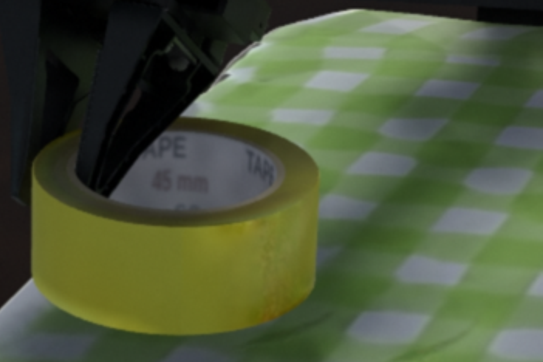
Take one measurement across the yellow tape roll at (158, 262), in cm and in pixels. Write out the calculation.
Real size ≈ 10.5 cm
Edge pixels: (32, 223), (316, 228)
Apparent size = √((316 - 32)² + (228 - 223)²) = 284 px
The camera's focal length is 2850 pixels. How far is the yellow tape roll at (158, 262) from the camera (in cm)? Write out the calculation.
Distance from the camera = focal length × real size / apparent size = 2850 × 10.5 / 284 = 105.4 cm
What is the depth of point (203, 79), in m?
1.11
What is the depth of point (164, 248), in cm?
102.2
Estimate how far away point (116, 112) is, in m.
1.06
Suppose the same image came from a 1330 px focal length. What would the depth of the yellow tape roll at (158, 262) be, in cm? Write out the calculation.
Distance from the camera = focal length × real size / apparent size = 1330 × 10.5 / 284 = 49.2 cm
